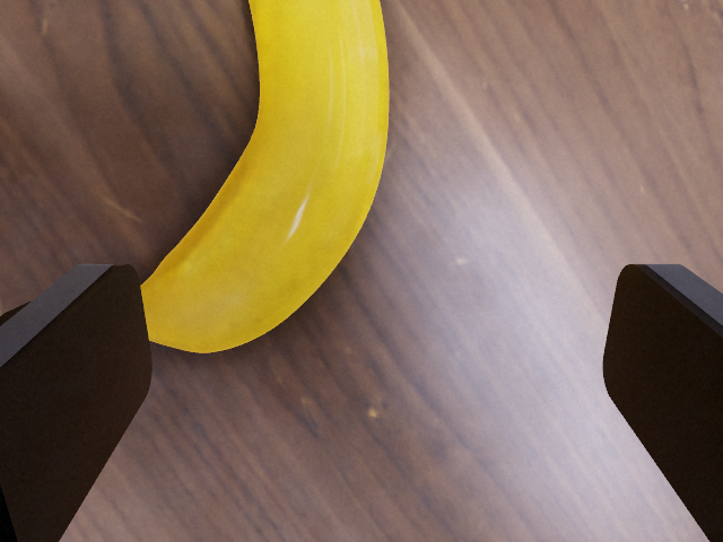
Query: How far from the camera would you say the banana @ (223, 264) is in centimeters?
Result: 14.8 cm.
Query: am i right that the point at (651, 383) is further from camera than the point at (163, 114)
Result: No.
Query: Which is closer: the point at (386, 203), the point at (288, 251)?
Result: The point at (288, 251).
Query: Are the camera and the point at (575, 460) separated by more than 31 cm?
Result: No.
